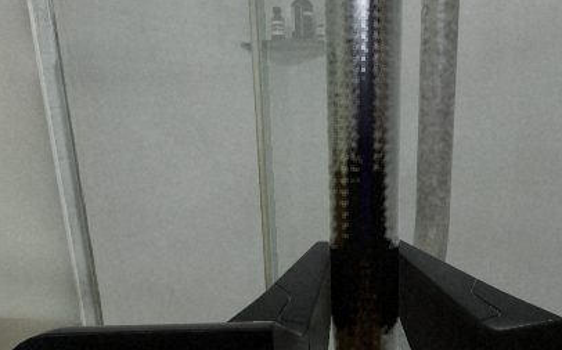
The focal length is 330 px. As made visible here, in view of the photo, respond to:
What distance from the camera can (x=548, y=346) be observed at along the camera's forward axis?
0.124 feet

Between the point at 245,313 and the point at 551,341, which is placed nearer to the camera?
the point at 551,341

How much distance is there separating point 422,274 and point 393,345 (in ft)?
0.090

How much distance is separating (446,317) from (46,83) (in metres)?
0.890

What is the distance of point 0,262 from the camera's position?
772mm

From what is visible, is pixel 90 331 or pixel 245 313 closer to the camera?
pixel 90 331

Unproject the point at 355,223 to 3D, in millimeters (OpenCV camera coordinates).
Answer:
(19, 11, 80)

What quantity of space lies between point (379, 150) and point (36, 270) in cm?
94.3

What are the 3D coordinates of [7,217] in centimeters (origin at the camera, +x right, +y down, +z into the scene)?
(-54.6, 8.3, 76.8)

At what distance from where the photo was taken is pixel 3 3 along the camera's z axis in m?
0.713

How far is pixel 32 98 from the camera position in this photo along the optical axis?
30.14 inches

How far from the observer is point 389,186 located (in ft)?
0.255

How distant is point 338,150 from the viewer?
3.10 inches

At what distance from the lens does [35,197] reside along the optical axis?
795 millimetres

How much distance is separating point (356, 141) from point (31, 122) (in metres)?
0.879

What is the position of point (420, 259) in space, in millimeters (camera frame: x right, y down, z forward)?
(37, 21, 83)

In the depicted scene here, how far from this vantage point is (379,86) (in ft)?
0.235

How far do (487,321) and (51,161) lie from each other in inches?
36.18

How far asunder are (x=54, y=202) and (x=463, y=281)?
3.020 ft

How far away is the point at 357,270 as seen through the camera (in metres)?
0.082
